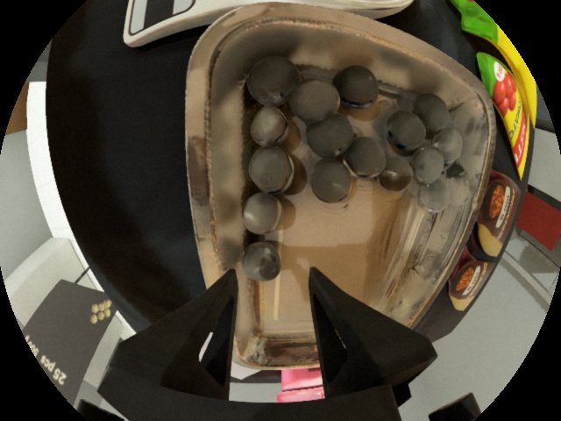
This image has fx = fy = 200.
Prompt: How far apart, point to point, are the brown pouch near (473, 271) and the spot at pixel (270, 87) (centimetres)?
Response: 31.8

Prompt: I want to know how far the spot at pixel (315, 30) is from the grey ball near (259, 264). Answer in centimetres.
Response: 14.5

Prompt: Which of the two, the brown pouch near (473, 271) or the spot at pixel (270, 87), is further from the camera?
Response: brown pouch near (473, 271)

Prompt: what's the gap in depth from the spot at pixel (236, 286) to the grey ball near (259, 264)
Answer in centimetres.
Response: 3.0

Prompt: Give an estimate of the distance between the spot at pixel (341, 214) and the spot at pixel (236, 286). Answer in centimetres.
Response: 9.6

